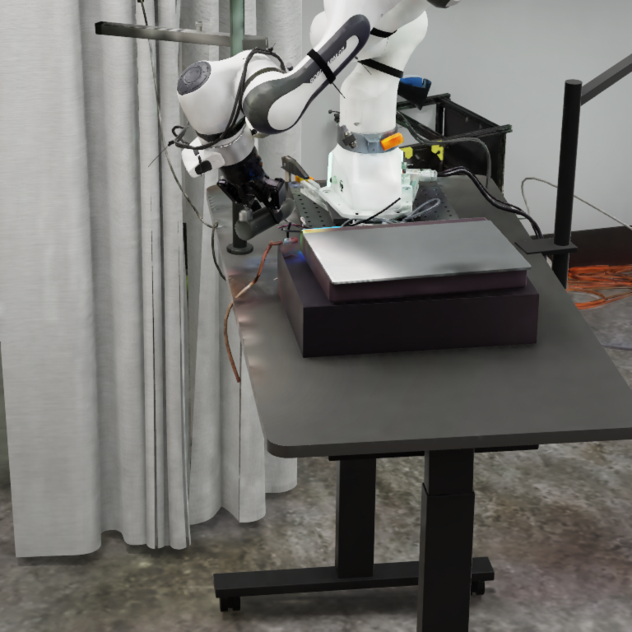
[request] What margin of depth does the surface at (216, 221) have over the black box at pixel (377, 332) (meters)?
[reply] 0.50
[request] From this vantage point, how far off is the black cylinder at pixel (259, 219) (meters)?
[reply] 3.47
[request] Find how much deeper the surface at (25, 581) is than the laptop at pixel (436, 257) in this image. Give it in meters.
[reply] 1.12
[request] please estimate depth for the surface at (310, 184)
Give it in meters.
[reply] 3.89
[request] Could you estimate how far the surface at (246, 67) is from the camera (meters)?
[reply] 3.28
[request] Give me the range from the camera to the surface at (559, 252). Give it in meters.
[reply] 3.68
